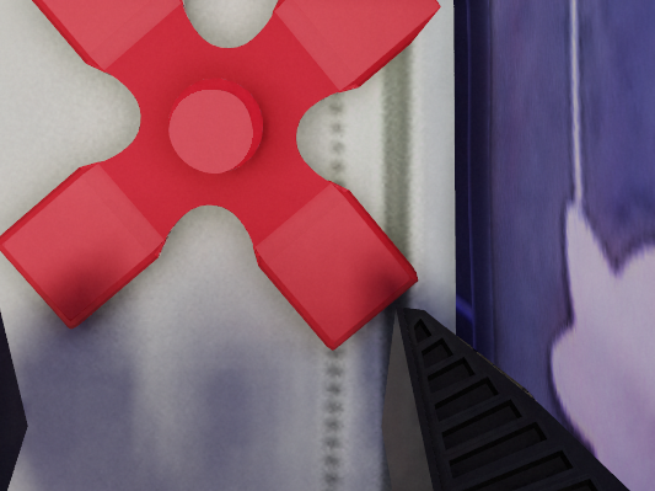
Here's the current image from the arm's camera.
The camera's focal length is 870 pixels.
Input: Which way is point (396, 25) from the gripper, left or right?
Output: Right
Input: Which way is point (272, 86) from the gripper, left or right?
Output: Right
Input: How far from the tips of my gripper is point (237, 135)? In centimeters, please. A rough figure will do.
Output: 7 cm
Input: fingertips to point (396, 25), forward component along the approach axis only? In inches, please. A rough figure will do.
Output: 4 in
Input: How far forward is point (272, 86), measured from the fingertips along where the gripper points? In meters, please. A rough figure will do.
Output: 0.09 m
